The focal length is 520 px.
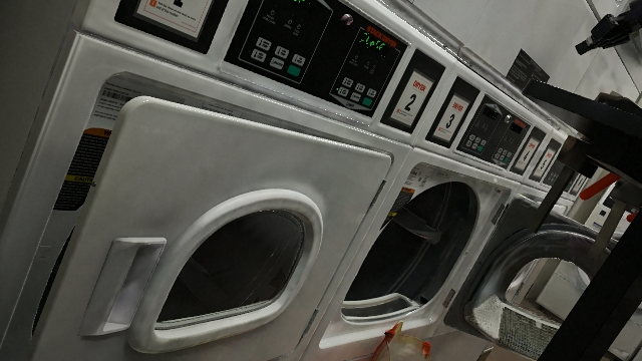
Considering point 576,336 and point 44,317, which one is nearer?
point 44,317

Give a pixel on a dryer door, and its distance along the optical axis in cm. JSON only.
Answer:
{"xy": [251, 235], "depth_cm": 77.3}

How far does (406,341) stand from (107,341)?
3.234 ft

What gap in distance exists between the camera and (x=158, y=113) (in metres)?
0.539

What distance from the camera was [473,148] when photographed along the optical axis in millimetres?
1224

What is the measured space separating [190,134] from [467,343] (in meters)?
1.749

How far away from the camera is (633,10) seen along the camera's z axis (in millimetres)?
1068

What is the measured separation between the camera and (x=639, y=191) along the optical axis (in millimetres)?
822

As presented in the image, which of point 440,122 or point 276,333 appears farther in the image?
point 440,122

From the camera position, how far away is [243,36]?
629mm

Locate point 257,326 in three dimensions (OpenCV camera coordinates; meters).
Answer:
(-0.109, 0.250, 0.898)

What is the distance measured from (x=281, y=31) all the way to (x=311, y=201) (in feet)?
0.917

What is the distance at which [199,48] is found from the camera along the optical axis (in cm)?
59.5

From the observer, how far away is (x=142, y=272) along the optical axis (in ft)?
2.097

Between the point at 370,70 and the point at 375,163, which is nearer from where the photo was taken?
the point at 370,70

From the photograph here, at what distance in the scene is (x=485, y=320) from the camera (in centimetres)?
157.6

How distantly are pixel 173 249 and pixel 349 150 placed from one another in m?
0.338

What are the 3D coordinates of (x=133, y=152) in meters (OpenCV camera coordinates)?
(-0.193, -0.028, 0.540)
